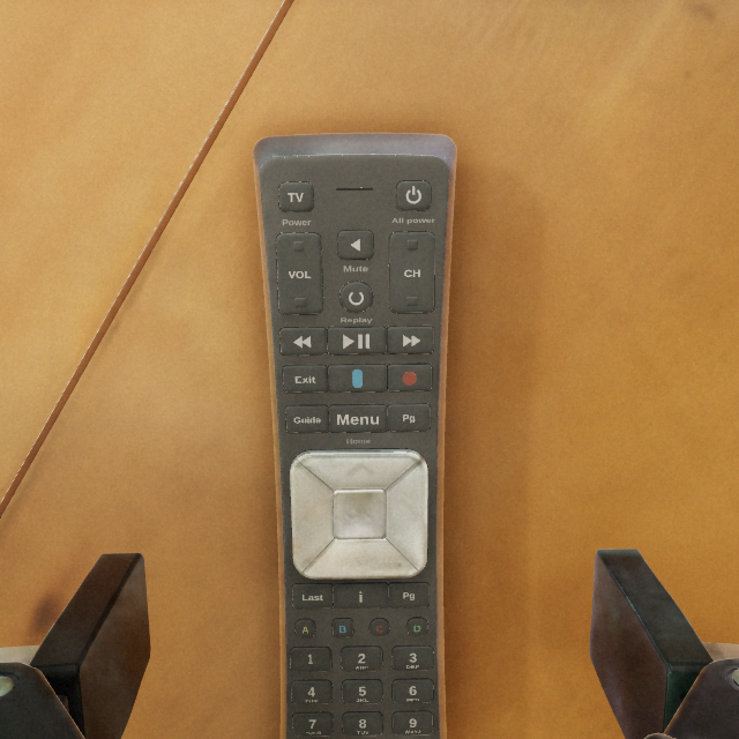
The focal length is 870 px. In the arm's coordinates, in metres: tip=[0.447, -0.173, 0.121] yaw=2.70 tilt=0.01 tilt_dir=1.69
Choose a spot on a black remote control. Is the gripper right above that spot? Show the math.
Black remote control: at (340, 427)
Where the gripper would land: (370, 470)
Offset right in the picture ≈ -0.007 m
Offset up in the picture ≈ 0.010 m
Picture right, in the arm's axes = (cos(yaw), sin(yaw)) = (cos(2.70), sin(2.70)) = (-0.904, 0.427)
Picture up, in the arm's axes = (-sin(yaw), cos(yaw)) = (-0.427, -0.904)
Move = offset right × picture right + offset up × picture up = -0.007 × (-0.904, 0.427) + 0.010 × (-0.427, -0.904) = (0.002, -0.012) m
Goal = tip + move = (0.447, -0.173) + (0.002, -0.012) = (0.449, -0.185) m
Distance to move = √(0.002² + (-0.012)²) = 0.012 m
Lined up (within 0.02 m)? 0.012 < 0.02, so yes
